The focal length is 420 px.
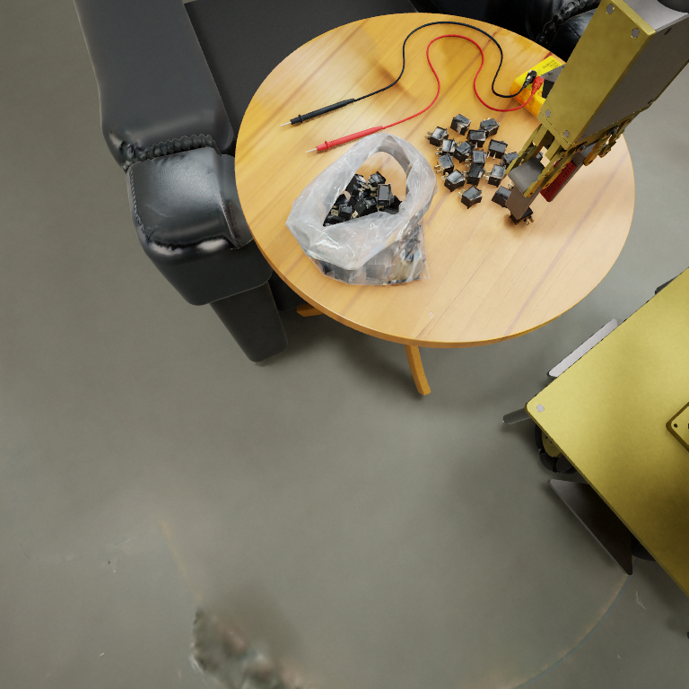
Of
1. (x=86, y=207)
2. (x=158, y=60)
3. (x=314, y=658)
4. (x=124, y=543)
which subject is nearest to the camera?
(x=158, y=60)

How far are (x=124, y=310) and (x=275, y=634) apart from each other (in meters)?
0.80

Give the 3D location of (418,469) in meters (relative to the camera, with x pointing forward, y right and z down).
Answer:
(0.939, 0.165, 0.279)

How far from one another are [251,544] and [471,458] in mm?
512

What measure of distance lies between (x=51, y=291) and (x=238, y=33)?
746 millimetres

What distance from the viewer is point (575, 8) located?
22.46 inches

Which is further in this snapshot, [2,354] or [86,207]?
[86,207]

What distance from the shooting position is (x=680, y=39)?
0.897 feet

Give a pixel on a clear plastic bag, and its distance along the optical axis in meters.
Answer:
[318, 221], 0.408 meters

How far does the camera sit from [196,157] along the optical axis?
493 millimetres

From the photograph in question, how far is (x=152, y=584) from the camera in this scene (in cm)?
85.8

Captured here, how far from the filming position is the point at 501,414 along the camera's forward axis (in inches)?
38.61

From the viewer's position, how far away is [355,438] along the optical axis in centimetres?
95.7

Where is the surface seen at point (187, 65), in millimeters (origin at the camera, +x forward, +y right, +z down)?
(519, -194, -345)

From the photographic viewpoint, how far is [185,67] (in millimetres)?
517

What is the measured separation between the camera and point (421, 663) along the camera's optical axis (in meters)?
0.83

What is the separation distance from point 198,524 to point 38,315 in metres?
0.65

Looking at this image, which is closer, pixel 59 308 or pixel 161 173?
pixel 161 173
